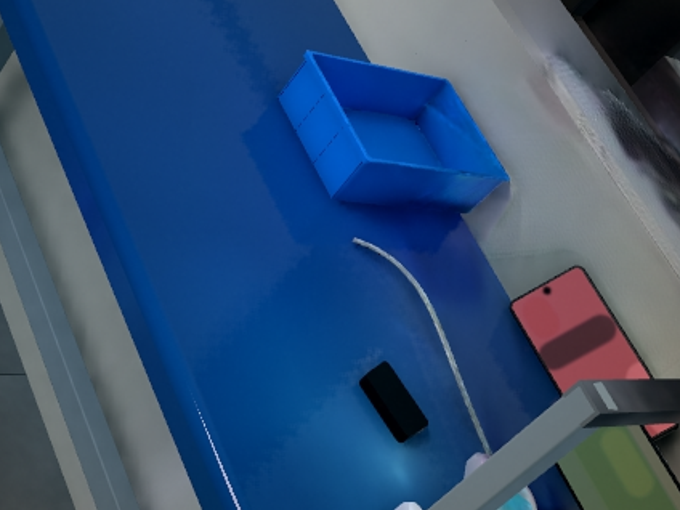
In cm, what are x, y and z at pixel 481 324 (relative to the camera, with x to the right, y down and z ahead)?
(12.2, 6.0, 114.4)

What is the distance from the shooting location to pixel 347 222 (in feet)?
3.68

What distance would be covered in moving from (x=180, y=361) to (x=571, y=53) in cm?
53.4

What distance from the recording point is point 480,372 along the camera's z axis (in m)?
1.09

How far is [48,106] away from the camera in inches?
39.71

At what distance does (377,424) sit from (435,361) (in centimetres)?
11.4

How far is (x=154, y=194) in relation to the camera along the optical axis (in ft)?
3.24

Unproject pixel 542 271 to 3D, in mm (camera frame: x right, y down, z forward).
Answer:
(185, 15, 1216)

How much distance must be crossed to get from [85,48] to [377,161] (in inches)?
10.08

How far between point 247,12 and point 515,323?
1.269 feet

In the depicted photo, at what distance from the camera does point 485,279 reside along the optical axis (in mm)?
1196

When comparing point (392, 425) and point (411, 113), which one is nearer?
point (392, 425)

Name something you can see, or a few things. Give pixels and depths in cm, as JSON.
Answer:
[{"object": "red screen phone", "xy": [574, 326], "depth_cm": 116.2}, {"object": "blue tray", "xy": [382, 153], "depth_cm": 123.0}]

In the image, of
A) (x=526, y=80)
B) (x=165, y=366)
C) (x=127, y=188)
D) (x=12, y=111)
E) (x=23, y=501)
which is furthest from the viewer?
(x=12, y=111)

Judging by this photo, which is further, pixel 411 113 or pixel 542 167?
pixel 411 113

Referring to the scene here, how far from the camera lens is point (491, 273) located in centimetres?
121.1

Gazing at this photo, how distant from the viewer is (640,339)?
1143 mm

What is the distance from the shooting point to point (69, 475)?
1.74m
